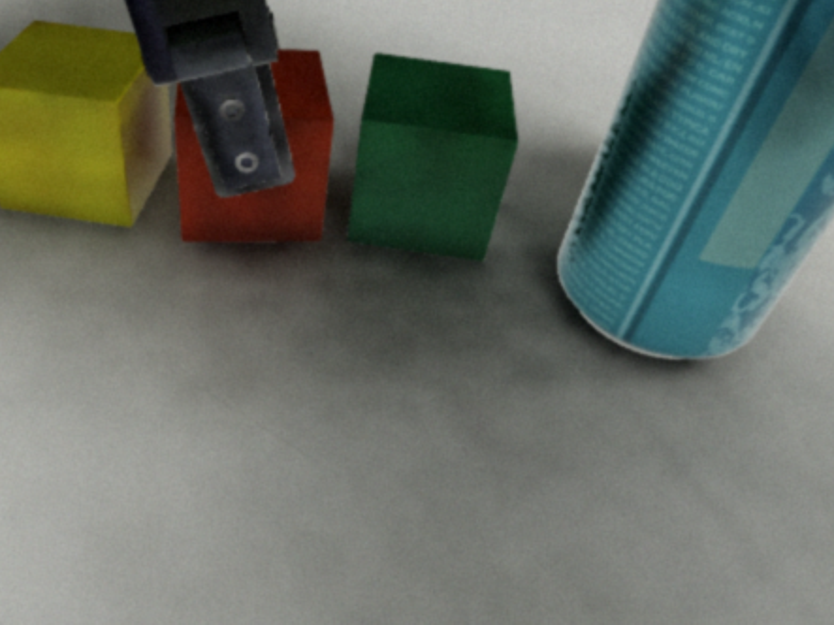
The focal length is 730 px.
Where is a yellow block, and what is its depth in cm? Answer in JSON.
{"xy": [63, 149], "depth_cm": 23.9}
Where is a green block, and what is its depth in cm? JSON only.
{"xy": [450, 174], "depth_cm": 23.7}
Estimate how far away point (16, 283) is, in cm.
23.4
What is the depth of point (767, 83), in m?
0.165
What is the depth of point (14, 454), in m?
0.188
